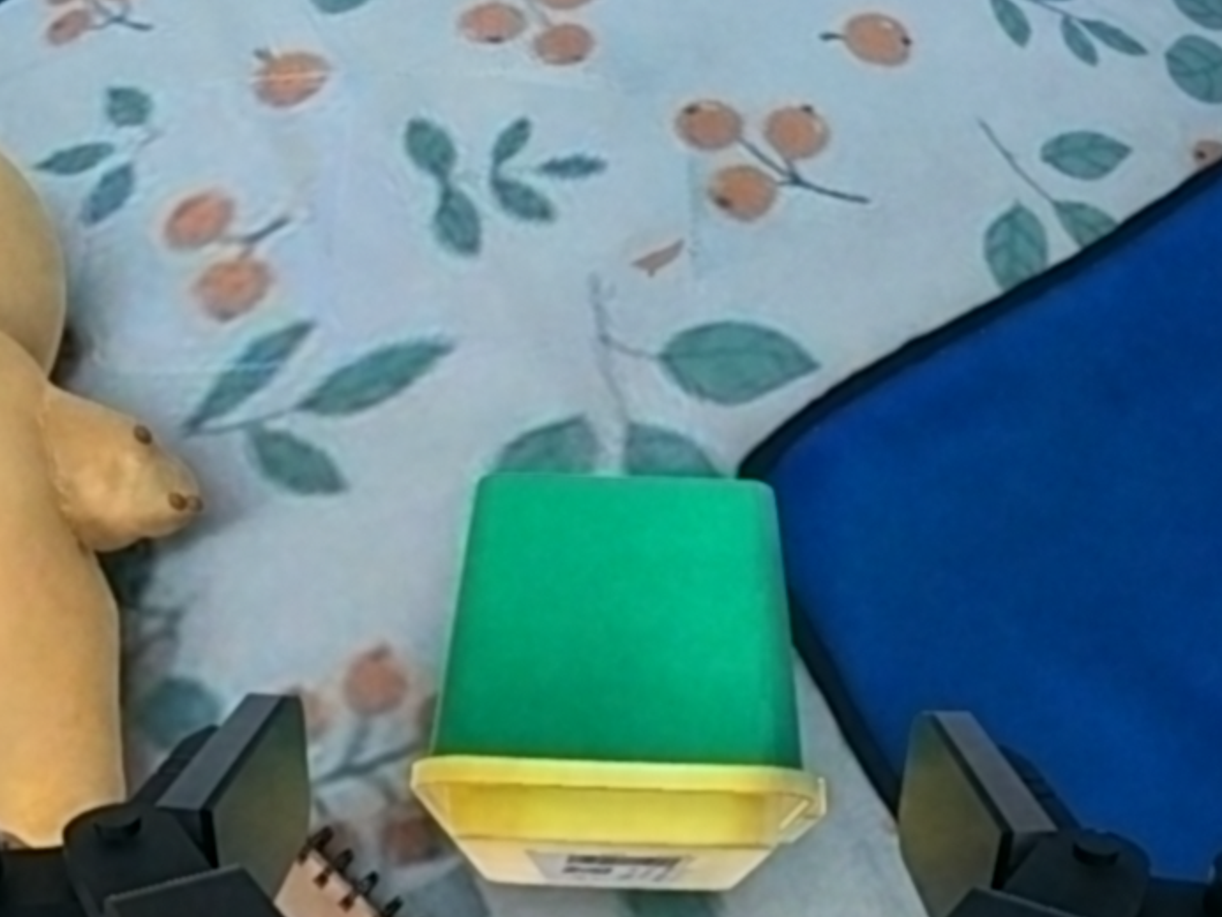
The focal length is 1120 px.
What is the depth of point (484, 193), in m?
0.327
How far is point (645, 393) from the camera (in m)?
0.305
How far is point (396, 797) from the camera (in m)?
0.278
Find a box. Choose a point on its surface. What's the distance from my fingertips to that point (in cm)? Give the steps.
Where the fingertips would meet: pixel (607, 756), depth ≈ 15.3 cm
Box: pixel (666, 727), depth ≈ 19.5 cm
Ahead = object depth - fingertip depth = 19.5 - 15.3 = 4.2 cm
Right of the fingertips ≈ 1.3 cm
Down from the fingertips ≈ 0.3 cm
Straight-line distance = √(ahead² + right² + down²) = √(4.2² + 1.3² + 0.3²) = 4.4 cm
